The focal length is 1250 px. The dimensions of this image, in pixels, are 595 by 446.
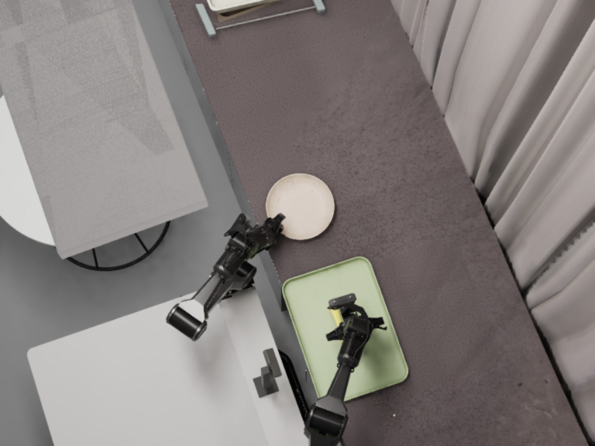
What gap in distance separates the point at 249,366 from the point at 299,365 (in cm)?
72.6

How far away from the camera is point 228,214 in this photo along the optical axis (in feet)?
14.48

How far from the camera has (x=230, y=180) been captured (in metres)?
4.28

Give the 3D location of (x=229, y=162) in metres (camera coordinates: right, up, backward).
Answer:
(-0.217, 0.195, -4.000)

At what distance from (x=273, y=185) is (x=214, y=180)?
901mm

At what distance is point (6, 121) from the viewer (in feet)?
12.46

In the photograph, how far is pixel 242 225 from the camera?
10.913 feet

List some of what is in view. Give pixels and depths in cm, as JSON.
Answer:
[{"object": "round plate", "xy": [300, 190], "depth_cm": 359.7}]

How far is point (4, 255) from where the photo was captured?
436.6 centimetres

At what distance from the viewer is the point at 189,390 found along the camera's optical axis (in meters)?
3.54

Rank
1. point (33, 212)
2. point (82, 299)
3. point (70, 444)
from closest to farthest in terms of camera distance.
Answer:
point (70, 444) < point (33, 212) < point (82, 299)

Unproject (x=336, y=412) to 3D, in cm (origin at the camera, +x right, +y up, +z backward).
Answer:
(9.7, -47.0, -310.1)

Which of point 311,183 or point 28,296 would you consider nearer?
point 311,183

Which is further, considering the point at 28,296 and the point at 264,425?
the point at 28,296

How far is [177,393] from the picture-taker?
3.54 meters

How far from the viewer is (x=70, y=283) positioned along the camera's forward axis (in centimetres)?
434.3

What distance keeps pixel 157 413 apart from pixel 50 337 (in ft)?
2.96

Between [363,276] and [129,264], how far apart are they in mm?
1121
